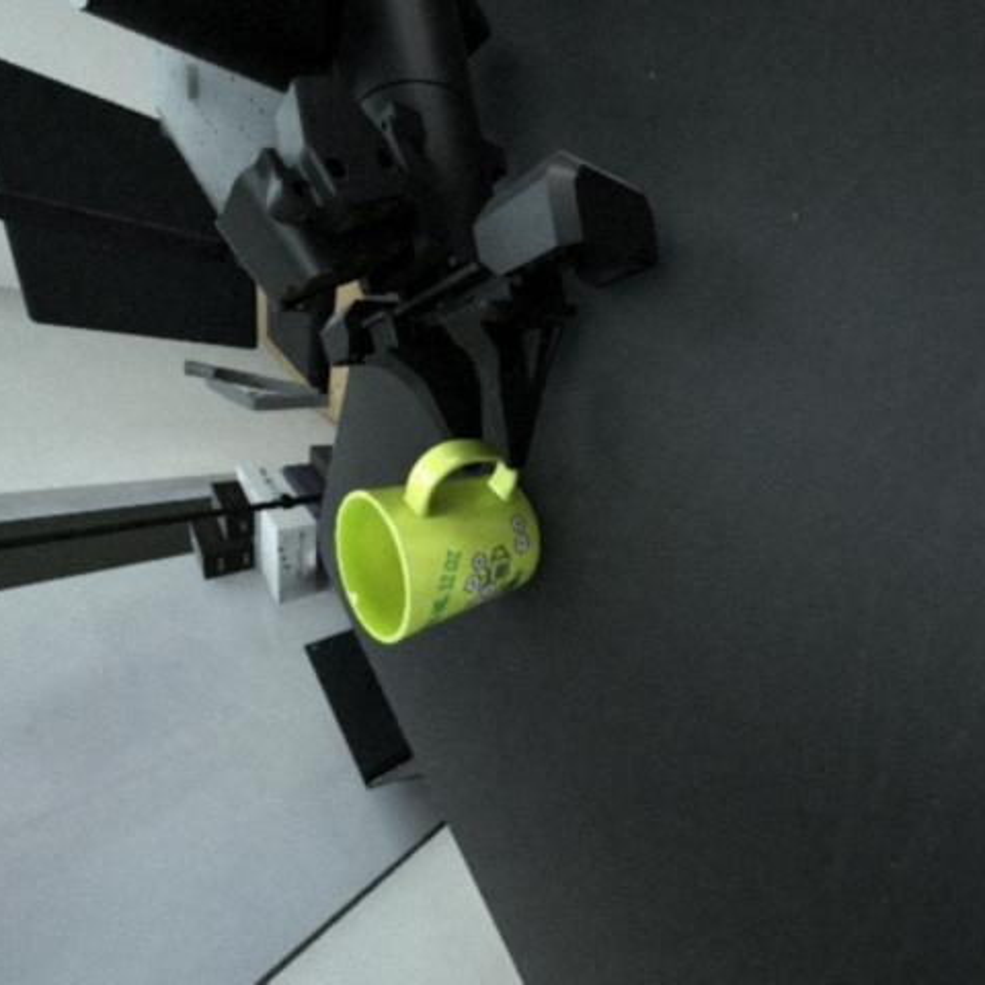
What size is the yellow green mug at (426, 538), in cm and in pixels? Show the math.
Actual span: about 12.4 cm
Endpoints: (343, 576), (525, 495)
Apparent span = sqrt((525 - 343)^2 + (576 - 495)^2) = 199 px
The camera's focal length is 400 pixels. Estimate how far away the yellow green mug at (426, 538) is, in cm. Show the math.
Depth = focal length * actual span / apparent span = 400 * 12.4 / 199 = 24.9 cm
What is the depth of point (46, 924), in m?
0.713
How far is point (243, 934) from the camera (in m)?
0.775
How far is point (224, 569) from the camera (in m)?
1.359
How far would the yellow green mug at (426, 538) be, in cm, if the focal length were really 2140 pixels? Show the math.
Depth = focal length * actual span / apparent span = 2140 * 12.4 / 199 = 133.3 cm
